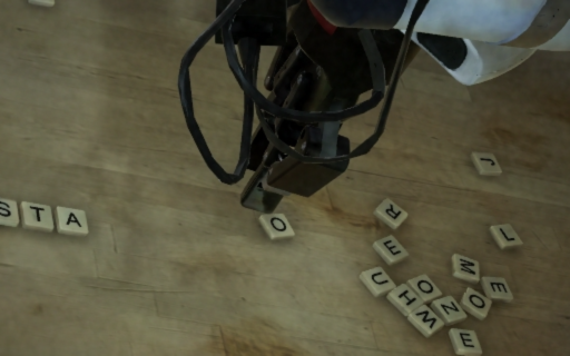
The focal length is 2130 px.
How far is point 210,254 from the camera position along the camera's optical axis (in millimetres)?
1326

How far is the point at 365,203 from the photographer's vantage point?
1.429 m

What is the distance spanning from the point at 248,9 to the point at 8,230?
0.241 m

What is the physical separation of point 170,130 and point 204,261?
113 mm

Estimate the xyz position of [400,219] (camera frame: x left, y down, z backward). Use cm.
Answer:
(-7.7, 2.8, -142.5)

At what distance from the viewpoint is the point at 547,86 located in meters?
1.625

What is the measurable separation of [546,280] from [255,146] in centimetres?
26.9

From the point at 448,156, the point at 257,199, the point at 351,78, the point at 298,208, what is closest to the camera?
the point at 351,78

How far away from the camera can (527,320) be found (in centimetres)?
141.8

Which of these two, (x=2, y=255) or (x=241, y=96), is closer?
(x=2, y=255)

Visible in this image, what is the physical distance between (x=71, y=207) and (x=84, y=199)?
0.041ft

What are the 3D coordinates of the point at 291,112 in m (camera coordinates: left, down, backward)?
(-0.003, -0.033, -1.074)

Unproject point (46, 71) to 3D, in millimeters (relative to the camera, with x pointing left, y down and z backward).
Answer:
(154, -69, -1377)

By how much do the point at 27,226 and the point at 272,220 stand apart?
17.6 centimetres

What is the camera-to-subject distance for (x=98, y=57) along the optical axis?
55.56 inches

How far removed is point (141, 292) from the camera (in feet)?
4.185

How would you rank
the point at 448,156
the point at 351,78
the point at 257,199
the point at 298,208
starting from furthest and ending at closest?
1. the point at 448,156
2. the point at 298,208
3. the point at 257,199
4. the point at 351,78

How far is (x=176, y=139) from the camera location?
1388 millimetres

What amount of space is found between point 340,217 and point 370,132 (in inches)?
3.94

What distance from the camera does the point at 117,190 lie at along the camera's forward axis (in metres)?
1.328

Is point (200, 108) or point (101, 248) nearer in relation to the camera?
point (101, 248)

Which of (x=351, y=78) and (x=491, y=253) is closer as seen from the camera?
(x=351, y=78)

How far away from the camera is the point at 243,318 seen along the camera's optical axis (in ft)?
4.260
